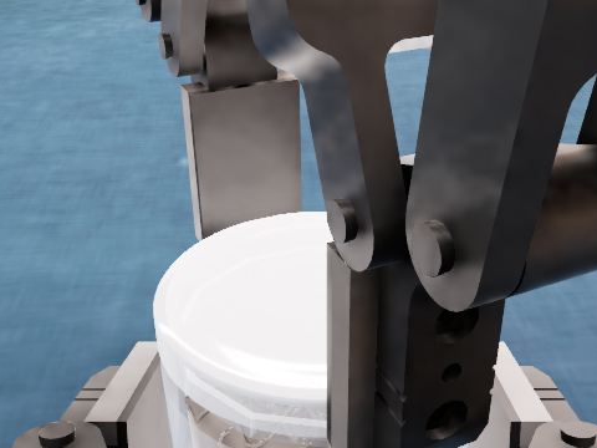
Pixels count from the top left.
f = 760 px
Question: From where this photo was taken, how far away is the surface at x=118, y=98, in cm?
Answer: Approximately 34.5 cm.

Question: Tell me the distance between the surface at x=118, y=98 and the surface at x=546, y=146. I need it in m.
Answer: Approximately 0.310 m.

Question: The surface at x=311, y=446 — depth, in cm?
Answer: Approximately 12.4 cm.

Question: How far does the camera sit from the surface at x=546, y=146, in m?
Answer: Approximately 0.056 m.

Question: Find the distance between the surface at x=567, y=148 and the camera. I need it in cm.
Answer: Approximately 7.3 cm.

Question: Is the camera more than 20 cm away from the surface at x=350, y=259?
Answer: No.

